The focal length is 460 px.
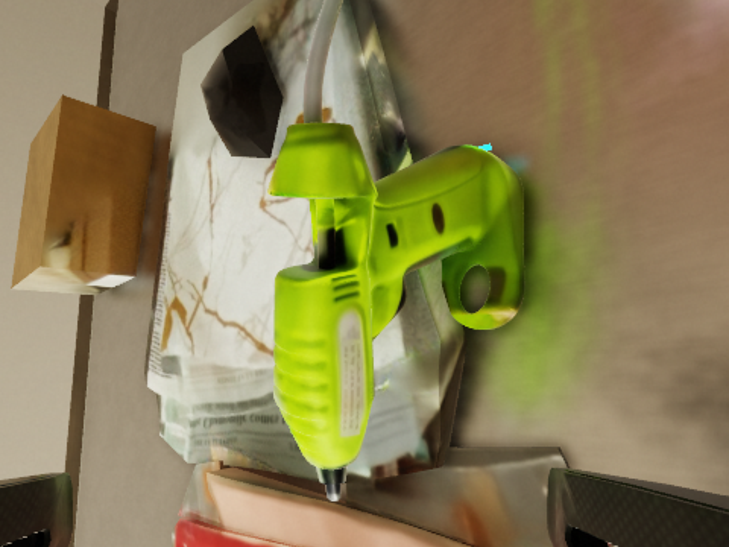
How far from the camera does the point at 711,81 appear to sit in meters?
0.20

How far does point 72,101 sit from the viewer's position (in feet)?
1.78

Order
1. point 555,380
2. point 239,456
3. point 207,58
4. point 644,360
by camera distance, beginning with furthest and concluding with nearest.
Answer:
point 207,58
point 239,456
point 555,380
point 644,360

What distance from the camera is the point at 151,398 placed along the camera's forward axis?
0.53m

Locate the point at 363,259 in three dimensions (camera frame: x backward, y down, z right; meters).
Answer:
(-0.180, -0.006, -0.001)

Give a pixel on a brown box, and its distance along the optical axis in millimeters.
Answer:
(110,187), 578 millimeters

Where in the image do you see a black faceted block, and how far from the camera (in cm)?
(248, 88), 36.7 cm

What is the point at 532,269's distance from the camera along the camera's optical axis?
0.25 m

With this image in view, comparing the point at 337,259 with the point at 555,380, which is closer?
the point at 337,259

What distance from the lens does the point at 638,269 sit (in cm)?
21.4

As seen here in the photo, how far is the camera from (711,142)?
201mm

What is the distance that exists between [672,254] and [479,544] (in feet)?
0.55

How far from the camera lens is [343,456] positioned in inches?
7.32

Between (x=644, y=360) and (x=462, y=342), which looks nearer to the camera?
(x=644, y=360)

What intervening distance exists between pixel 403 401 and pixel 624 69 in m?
0.20

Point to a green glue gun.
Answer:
[435, 199]

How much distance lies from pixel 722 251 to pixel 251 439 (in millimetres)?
338

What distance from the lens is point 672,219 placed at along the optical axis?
0.21 m

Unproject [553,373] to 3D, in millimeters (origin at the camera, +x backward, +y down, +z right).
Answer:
(-233, 48, 91)

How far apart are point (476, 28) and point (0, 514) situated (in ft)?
1.02
